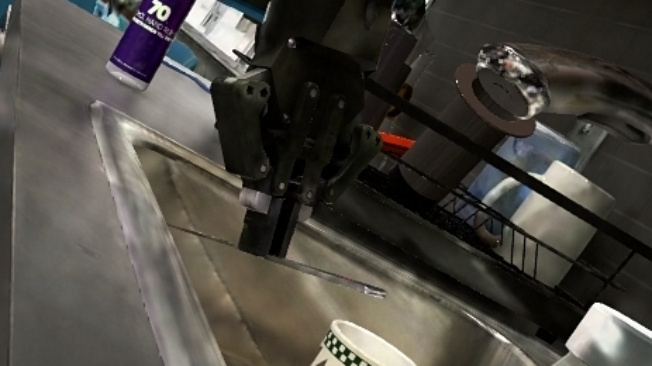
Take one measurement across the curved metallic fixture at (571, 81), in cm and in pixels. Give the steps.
True size ≈ 3.7 cm
Opposite edges: (564, 113), (578, 52)
Size in pixels = sqrt((578 - 564)^2 + (113 - 52)^2) = 63 px
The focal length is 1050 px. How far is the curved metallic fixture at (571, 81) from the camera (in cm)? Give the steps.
Distance from the camera = focal length * true size / size in pixels = 1050 * 3.7 / 63 = 61.7 cm
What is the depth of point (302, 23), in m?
0.603
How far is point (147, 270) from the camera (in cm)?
45.3
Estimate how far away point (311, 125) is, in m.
0.631
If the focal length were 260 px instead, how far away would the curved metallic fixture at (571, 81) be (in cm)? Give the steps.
Distance from the camera = focal length * true size / size in pixels = 260 * 3.7 / 63 = 15.3 cm
